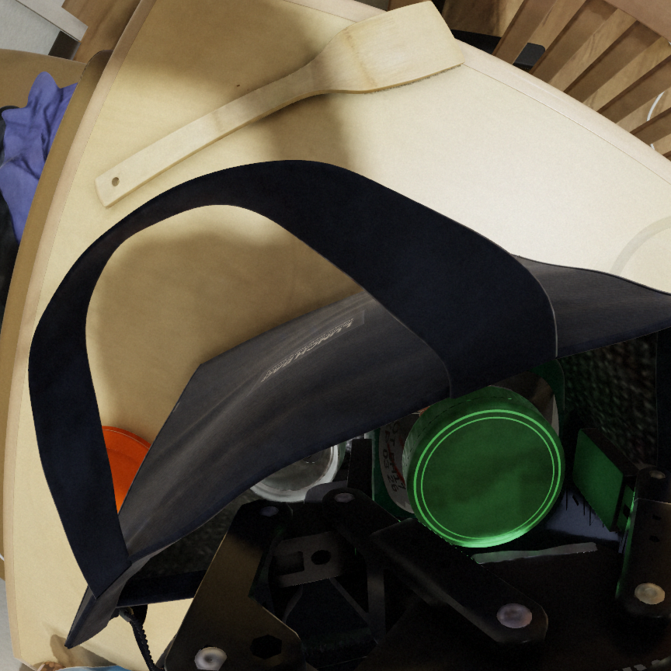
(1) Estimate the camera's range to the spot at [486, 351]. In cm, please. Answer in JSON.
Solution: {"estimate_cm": 8.4}
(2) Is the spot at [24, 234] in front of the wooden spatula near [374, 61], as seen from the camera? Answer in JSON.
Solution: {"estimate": false}
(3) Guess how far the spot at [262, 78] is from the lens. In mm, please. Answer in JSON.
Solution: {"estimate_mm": 323}
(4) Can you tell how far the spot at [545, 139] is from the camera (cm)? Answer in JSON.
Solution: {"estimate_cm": 31.1}
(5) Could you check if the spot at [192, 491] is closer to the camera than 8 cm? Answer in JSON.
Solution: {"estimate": false}
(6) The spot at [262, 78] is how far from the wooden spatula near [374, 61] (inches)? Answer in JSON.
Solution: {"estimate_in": 3.4}
